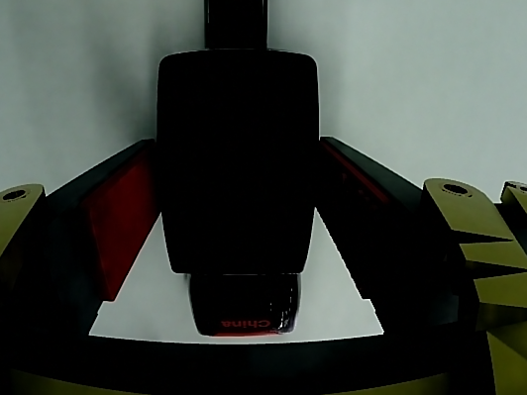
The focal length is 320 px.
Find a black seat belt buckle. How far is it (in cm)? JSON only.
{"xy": [235, 180], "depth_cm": 9.0}
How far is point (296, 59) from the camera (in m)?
0.079
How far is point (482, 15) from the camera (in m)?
0.081
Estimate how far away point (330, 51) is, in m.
0.097
